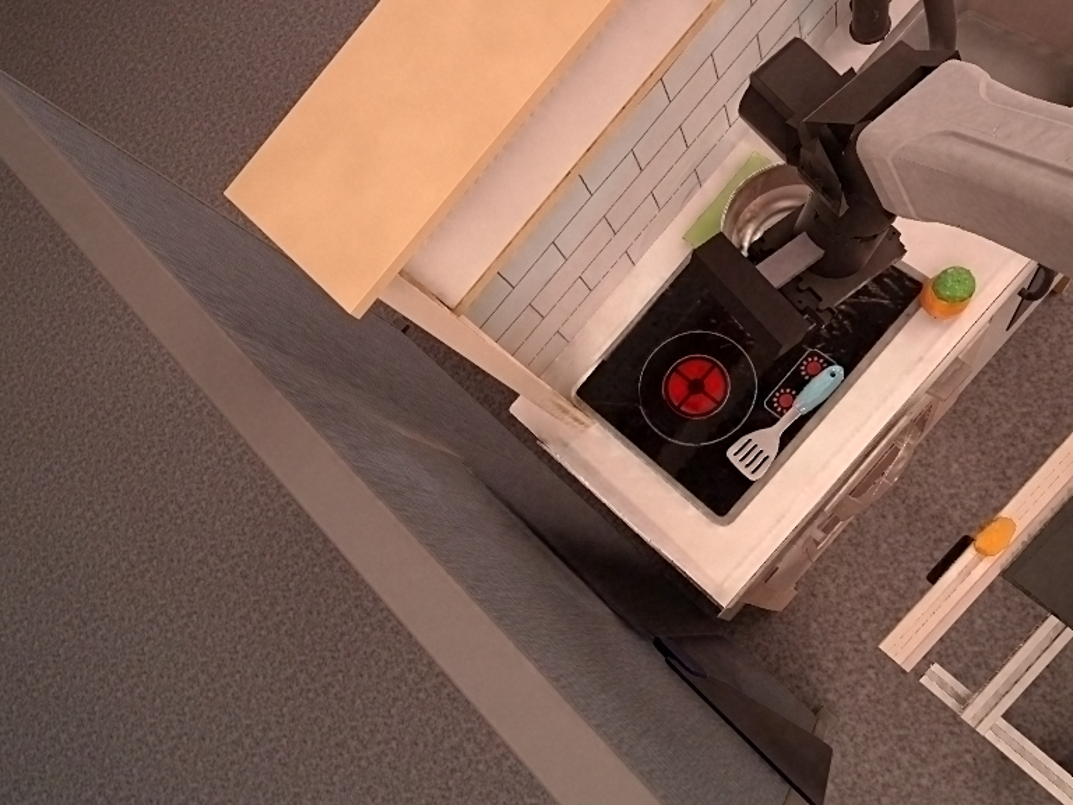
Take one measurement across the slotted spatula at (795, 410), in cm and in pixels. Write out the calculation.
Physical size ≈ 12.4 cm
Opposite edges: (737, 469), (840, 366)
Apparent size = √((840 - 737)² + (469 - 366)²) = 146 px
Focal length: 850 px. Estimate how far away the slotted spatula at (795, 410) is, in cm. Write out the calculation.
Distance = focal length · physical size / apparent size = 850 · 12.4 / 146 = 72.2 cm
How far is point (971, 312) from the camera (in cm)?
71.0
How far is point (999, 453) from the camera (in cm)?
125.3
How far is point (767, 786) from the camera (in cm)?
66.6
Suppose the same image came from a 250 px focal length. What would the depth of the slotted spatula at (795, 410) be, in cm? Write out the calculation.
Distance = focal length · physical size / apparent size = 250 · 12.4 / 146 = 21.2 cm
